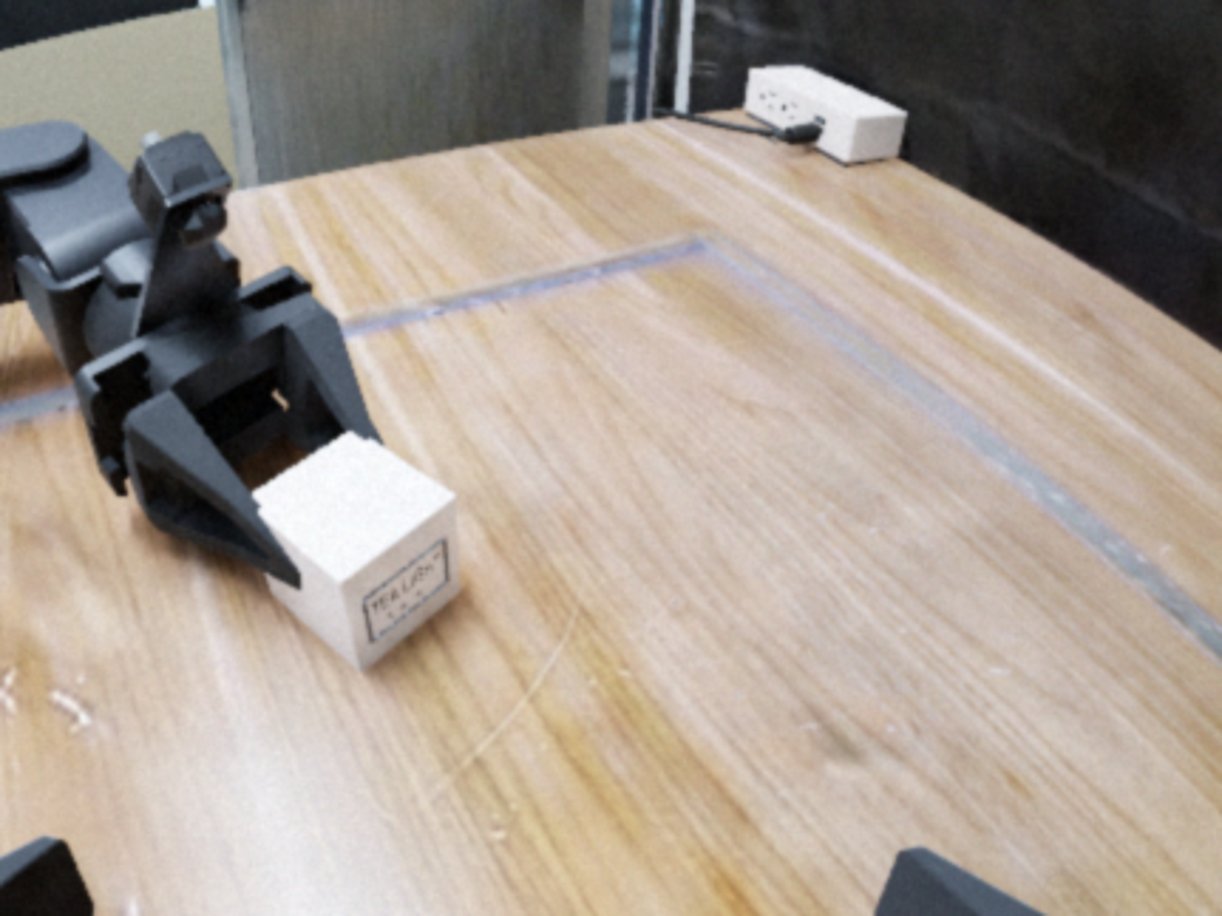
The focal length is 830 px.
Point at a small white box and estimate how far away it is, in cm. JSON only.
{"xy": [378, 554], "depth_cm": 24.7}
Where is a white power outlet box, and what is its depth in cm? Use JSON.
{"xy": [869, 134], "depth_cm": 63.8}
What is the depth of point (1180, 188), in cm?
43.2
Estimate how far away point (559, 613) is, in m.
0.289
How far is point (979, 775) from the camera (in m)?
0.221
